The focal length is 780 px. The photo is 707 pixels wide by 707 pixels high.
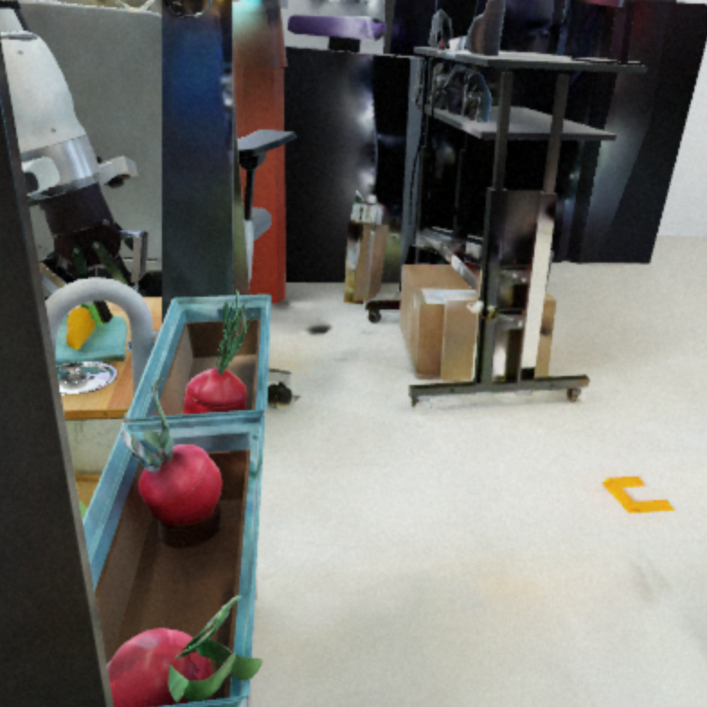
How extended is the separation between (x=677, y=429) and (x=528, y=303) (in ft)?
1.80

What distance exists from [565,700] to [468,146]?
1860 mm

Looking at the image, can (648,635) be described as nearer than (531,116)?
Yes

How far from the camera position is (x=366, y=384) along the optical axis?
7.763 feet

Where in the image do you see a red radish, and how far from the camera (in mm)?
(222, 394), 637 mm

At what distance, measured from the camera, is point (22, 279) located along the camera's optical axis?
0.19 m

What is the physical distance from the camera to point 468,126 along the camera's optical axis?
2.02 metres

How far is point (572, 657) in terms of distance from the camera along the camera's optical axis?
136.0 centimetres

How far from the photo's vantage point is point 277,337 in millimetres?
2694

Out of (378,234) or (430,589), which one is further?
(378,234)

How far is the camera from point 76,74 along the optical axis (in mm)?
1545

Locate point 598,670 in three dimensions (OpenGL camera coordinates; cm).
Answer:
(41.9, -53.6, -133.3)

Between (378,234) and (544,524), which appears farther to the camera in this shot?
(378,234)

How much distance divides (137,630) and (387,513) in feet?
4.29

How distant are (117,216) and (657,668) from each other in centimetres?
135.9

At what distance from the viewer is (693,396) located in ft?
7.58

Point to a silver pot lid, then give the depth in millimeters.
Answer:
[99,371], 1043 millimeters

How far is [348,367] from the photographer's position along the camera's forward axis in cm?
247.2

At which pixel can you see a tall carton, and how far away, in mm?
(357, 274), 2970 mm

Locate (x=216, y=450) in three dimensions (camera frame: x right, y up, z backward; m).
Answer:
(-0.096, -0.068, -0.582)
